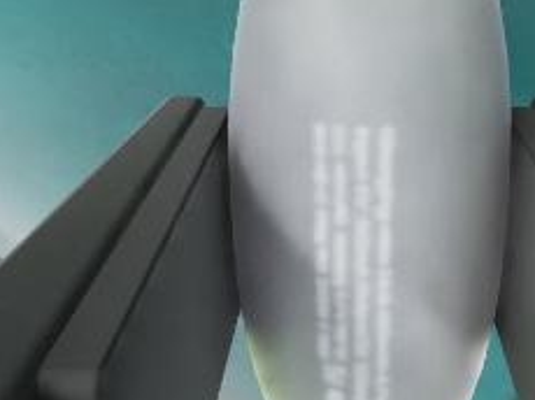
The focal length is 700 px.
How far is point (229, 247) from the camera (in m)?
0.068
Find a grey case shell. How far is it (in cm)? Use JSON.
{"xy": [366, 1], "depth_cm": 5.3}
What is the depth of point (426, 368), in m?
0.062
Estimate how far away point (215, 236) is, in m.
0.061
